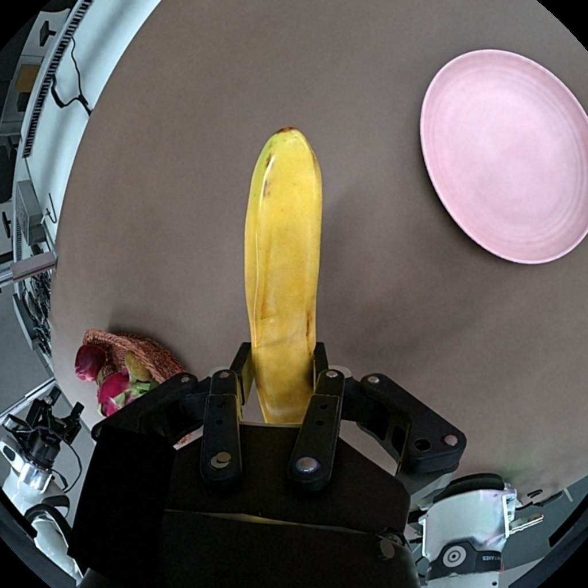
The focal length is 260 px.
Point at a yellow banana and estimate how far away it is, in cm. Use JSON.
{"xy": [285, 329], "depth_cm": 13.7}
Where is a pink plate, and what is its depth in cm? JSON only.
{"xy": [537, 157], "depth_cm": 14.6}
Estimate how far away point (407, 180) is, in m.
0.21
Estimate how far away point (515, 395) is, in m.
0.23
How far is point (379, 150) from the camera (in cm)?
20.9
